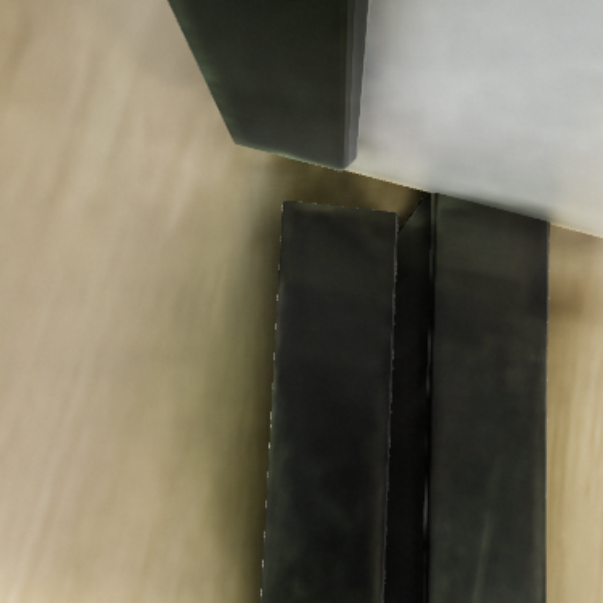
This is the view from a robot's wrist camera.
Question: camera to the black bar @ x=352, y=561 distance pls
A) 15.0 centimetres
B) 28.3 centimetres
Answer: A

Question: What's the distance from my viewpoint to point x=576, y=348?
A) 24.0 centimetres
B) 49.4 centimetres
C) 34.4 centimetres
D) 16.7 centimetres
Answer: D

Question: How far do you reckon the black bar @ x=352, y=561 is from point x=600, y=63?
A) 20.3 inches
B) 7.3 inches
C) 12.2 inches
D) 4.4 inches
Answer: D

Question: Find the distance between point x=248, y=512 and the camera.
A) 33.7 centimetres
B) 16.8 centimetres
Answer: B

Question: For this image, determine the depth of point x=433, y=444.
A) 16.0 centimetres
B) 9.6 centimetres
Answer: A

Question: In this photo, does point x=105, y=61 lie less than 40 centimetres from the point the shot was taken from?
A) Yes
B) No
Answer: A

